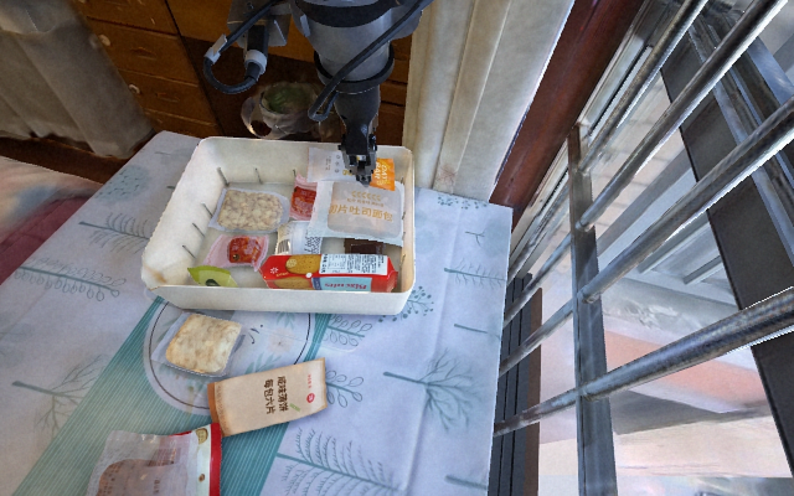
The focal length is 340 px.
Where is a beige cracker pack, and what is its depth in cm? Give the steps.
Pixel: (230, 403)
Opposite edges: (209, 411), (325, 384)
Apparent span = √((325 − 209)² + (411 − 384)²) = 119 px
True span ≈ 12.9 cm
Distance = focal length × true span / apparent span = 340 × 12.9 / 119 = 36.9 cm
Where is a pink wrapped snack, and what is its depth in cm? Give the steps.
Pixel: (251, 252)
Opposite edges: (210, 247), (266, 253)
Apparent span = √((266 − 210)² + (253 − 247)²) = 56 px
True span ≈ 8.0 cm
Distance = focal length × true span / apparent span = 340 × 8.0 / 56 = 48.6 cm
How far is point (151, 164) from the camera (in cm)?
59.3
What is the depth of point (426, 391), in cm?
41.4
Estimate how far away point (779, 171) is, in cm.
28.2
